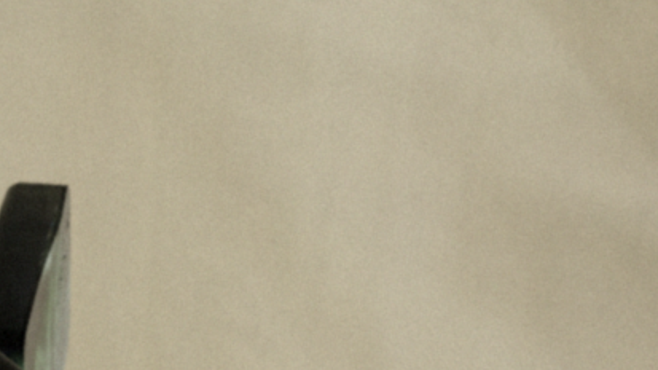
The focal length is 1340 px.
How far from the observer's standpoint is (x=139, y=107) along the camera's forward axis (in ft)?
0.732

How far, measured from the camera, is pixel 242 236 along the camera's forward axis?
21.5cm

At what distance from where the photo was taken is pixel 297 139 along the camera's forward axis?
0.206 m

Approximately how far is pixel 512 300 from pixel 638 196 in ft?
0.081

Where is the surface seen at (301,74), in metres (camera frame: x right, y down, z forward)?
(-0.004, -0.017, 0.203)

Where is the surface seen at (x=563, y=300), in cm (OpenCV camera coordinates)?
(3.2, 1.6, 18.5)

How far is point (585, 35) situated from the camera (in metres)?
0.176

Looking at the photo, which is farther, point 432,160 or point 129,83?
point 129,83

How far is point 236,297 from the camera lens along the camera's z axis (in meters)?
0.219

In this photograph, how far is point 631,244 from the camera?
17.8 centimetres

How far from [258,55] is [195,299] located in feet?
0.146

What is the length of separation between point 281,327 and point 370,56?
4.8 cm

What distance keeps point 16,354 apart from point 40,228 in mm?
23

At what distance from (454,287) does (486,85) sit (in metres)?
0.030

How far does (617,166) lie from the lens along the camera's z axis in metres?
0.177

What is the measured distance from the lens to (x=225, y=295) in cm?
22.0

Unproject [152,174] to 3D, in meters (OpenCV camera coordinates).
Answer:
(-0.030, -0.002, 0.224)

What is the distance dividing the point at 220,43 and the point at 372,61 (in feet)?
0.093

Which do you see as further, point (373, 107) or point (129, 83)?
point (129, 83)

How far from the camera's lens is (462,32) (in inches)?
7.33
